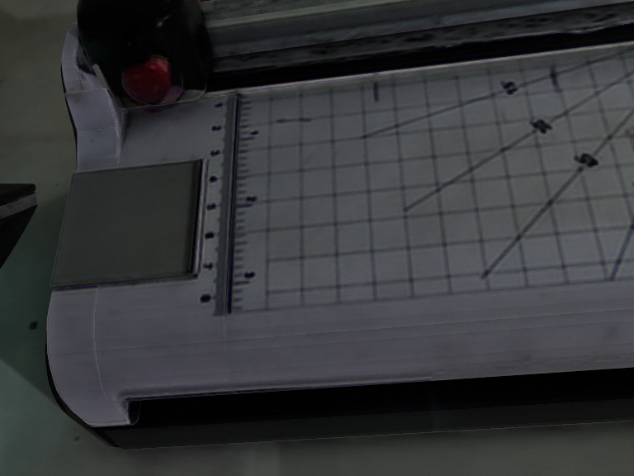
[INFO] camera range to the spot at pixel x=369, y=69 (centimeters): 24
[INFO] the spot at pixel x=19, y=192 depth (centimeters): 15
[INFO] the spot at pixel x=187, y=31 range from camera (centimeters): 23
